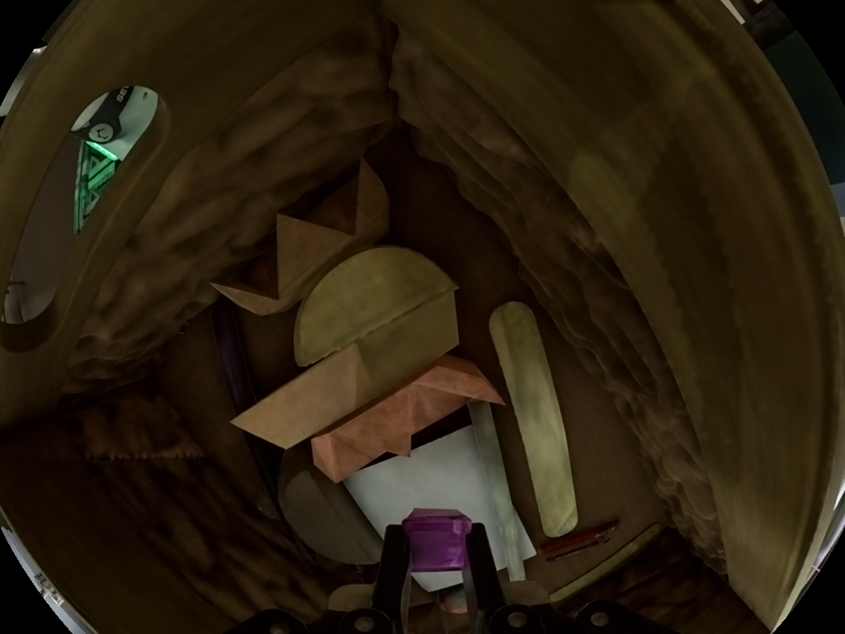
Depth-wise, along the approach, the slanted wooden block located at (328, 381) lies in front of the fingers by 15 millimeters.
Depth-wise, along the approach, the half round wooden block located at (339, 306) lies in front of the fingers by 13 millimeters.
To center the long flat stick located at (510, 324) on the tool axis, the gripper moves 30 millimeters to the right and 73 millimeters up.
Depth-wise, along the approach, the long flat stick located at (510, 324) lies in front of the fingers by 34 millimeters.
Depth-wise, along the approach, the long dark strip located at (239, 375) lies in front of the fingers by 30 millimeters.
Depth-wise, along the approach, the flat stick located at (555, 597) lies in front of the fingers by 43 millimeters.
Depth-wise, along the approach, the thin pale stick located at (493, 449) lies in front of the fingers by 25 millimeters.
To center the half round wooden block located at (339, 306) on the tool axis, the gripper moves 31 millimeters to the left and 80 millimeters up.
